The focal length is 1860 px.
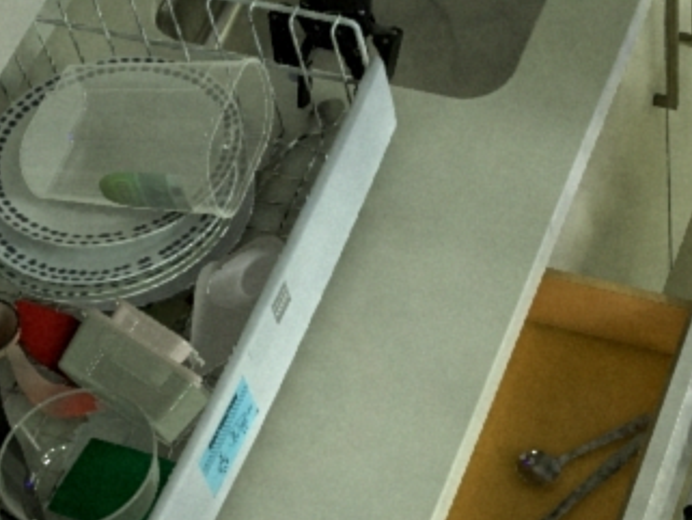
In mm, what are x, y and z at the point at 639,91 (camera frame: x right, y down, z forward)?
(352, -202, 2234)

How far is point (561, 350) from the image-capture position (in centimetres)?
195.2

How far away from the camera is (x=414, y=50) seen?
7.219 feet

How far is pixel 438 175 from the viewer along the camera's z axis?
1.902m

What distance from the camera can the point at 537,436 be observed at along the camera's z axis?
74.64 inches

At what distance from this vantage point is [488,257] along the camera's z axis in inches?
72.17

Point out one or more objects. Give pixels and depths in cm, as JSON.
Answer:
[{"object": "dish drainer", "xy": [227, 428], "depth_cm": 165.2}, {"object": "clear plastic container", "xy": [169, 111], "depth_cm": 175.6}, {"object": "clear bowl", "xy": [59, 428], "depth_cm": 172.9}]

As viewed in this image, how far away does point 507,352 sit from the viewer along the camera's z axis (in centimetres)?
179.2

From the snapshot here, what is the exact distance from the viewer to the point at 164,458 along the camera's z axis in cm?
169.9

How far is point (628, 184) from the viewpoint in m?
2.293

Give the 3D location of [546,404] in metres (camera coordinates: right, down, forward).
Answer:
(0.207, 0.149, 1.917)
